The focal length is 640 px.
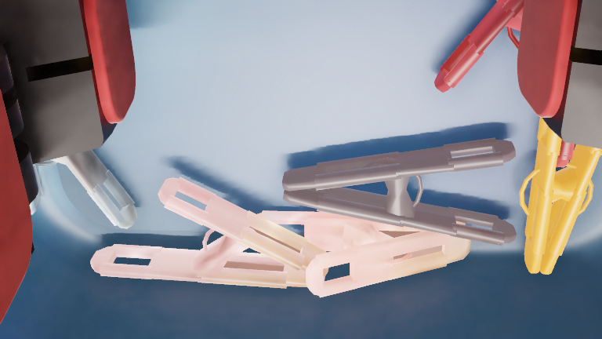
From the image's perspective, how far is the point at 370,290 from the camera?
21.9 centimetres

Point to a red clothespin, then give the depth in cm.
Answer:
[480, 40], 17.6 cm

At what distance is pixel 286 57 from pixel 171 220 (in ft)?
0.242

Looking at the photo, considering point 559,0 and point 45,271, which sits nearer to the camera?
point 559,0

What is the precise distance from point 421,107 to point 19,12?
0.120 m

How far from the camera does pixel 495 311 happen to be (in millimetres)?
209

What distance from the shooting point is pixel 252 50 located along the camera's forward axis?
0.197 m

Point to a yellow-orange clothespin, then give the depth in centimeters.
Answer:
[566, 195], 19.5 centimeters

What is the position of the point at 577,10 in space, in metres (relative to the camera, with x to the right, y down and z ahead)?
(0.054, -0.031, 0.126)

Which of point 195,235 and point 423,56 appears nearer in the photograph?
point 423,56

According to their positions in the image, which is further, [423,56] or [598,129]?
[423,56]

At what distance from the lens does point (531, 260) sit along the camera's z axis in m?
0.208

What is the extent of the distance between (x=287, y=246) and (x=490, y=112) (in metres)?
0.078

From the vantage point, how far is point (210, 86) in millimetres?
204

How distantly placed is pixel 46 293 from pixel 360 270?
0.353ft

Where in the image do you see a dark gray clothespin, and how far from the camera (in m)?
(332,177), 0.199 m

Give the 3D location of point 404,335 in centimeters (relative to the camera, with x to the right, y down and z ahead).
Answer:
(3.3, 5.3, 20.5)

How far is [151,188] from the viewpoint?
0.223 metres

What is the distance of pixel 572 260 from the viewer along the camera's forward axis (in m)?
0.218

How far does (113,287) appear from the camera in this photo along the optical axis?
22.7cm
